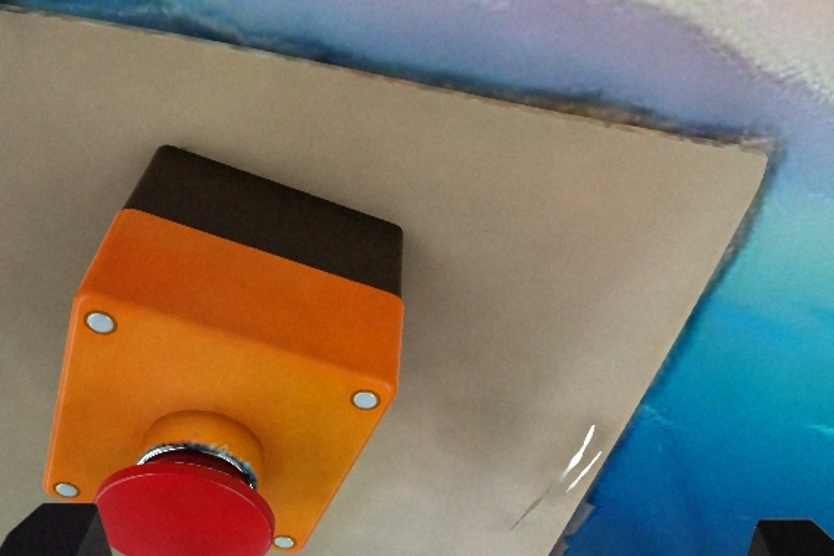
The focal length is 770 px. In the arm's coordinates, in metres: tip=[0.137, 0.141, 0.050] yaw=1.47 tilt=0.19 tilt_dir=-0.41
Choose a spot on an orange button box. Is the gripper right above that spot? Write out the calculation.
Orange button box: at (287, 372)
Where the gripper would land: (441, 108)
Gap right in the image: about -0.031 m
Gap up in the image: about -0.030 m
Image right, in the arm's axes = (cos(yaw), sin(yaw)) = (cos(1.47), sin(1.47)) = (0.101, 0.995)
Image up, in the arm's axes = (-sin(yaw), cos(yaw)) = (-0.995, 0.101)
Move = gap right * image right + gap up * image up = -0.031 * (0.101, 0.995) + (-0.030) * (-0.995, 0.101) = (0.027, -0.034) m
New position = tip + move = (0.137, 0.141) + (0.027, -0.034) = (0.164, 0.107) m
Distance to move = sqrt(0.027^2 + (-0.034)^2) = 0.043 m
Lined up (within 0.02 m)? 0.043 >= 0.02, so no
